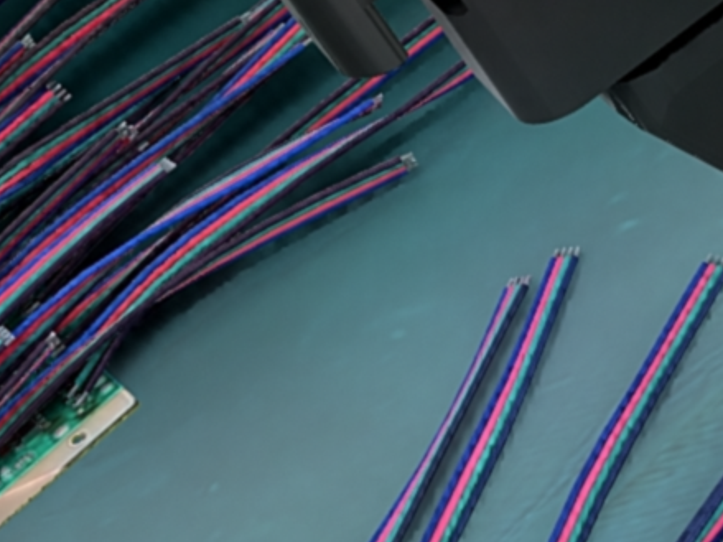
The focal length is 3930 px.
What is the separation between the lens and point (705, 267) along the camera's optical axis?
1.985 ft

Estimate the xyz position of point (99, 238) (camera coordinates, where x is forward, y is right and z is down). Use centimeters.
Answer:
(65.9, -4.4, -0.6)

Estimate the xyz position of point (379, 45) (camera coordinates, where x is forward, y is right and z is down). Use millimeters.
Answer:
(362, 2, -21)

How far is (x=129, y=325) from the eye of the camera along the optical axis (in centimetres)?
64.1

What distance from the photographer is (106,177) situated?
66.2 cm

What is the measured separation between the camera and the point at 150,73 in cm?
66.6

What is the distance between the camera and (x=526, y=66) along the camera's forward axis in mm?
366

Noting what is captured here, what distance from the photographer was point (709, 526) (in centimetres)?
56.6

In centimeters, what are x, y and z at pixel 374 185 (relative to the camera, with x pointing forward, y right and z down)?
(64.5, 0.2, -1.4)

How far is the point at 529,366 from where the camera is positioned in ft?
1.989

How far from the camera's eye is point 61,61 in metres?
0.682

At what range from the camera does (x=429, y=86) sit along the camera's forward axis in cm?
64.6
